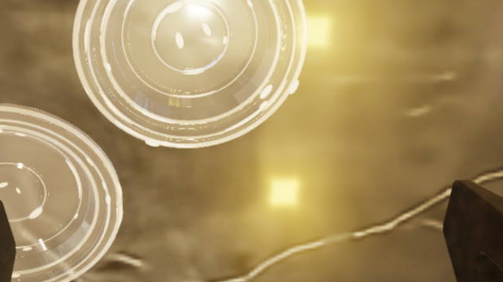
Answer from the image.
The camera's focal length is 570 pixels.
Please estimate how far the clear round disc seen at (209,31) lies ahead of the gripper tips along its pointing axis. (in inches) 4.4 in
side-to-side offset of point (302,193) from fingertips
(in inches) right 1.5 in
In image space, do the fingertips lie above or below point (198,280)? above
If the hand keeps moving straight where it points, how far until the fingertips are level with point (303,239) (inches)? 4.3 in
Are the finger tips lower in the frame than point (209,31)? yes
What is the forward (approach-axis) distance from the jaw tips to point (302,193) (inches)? 4.4 in
